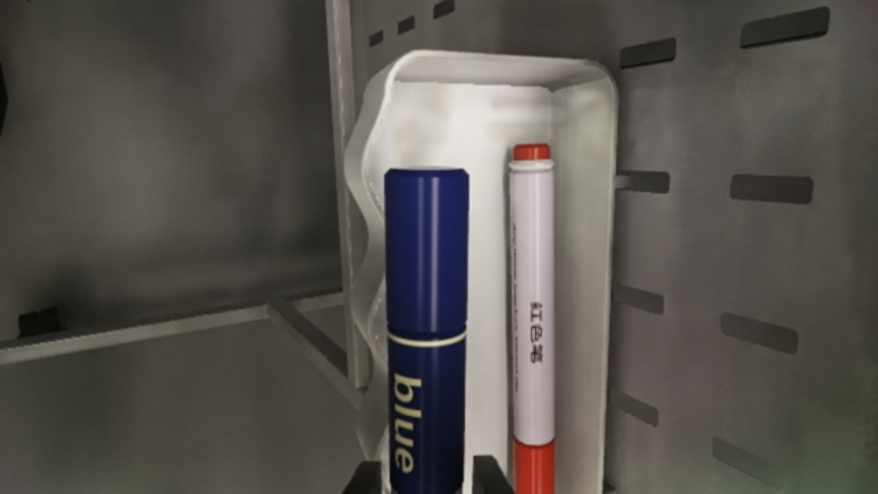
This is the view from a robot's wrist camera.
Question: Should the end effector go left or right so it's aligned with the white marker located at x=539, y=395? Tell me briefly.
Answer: I'd say right.

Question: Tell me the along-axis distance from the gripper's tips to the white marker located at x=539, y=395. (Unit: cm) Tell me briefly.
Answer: 8.1 cm ahead.

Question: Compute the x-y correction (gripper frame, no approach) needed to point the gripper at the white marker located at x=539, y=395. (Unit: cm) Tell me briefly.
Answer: Shift 4.1 cm right and 1.6 cm down.

